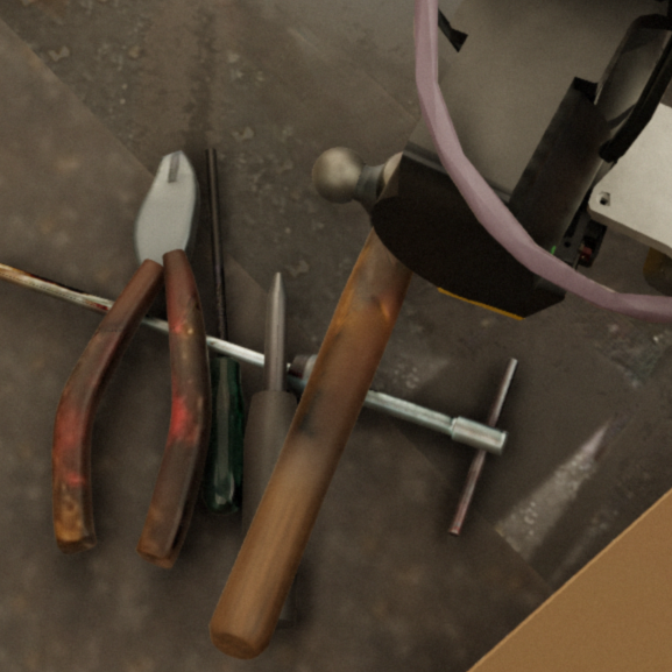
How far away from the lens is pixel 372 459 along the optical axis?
91.0cm

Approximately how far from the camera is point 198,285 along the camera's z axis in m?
0.947

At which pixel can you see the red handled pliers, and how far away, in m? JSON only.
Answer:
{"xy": [72, 510], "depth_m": 0.877}

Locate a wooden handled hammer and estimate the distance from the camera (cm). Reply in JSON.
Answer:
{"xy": [353, 334], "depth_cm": 82.4}

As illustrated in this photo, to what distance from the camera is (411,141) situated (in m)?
0.653

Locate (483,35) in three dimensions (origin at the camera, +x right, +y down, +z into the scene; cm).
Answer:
(4.5, -9.1, 66.8)

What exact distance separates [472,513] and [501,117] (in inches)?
10.97

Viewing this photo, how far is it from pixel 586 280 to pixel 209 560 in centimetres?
29.7

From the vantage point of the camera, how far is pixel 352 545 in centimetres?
89.6

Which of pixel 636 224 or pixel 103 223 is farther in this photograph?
pixel 103 223

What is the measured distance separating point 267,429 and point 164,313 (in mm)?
85

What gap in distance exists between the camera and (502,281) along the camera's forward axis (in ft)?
2.247

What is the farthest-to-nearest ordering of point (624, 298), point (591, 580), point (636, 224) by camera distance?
1. point (636, 224)
2. point (624, 298)
3. point (591, 580)

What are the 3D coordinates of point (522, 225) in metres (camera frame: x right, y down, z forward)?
(0.056, -0.033, 0.664)

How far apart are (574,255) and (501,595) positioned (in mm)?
172

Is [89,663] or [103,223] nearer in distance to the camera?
[89,663]

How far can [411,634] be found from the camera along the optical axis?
2.887ft

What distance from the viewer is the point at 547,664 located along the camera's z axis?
0.486m

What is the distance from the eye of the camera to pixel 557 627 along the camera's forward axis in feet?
1.603
